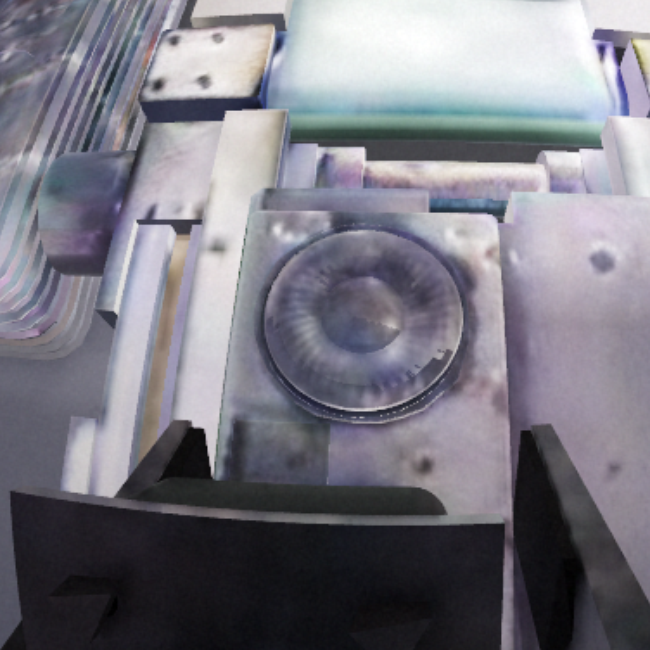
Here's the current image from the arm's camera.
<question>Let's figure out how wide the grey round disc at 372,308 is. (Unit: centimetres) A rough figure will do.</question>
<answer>4 centimeters.</answer>
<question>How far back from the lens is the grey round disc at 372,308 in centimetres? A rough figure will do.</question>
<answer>14 centimeters.</answer>
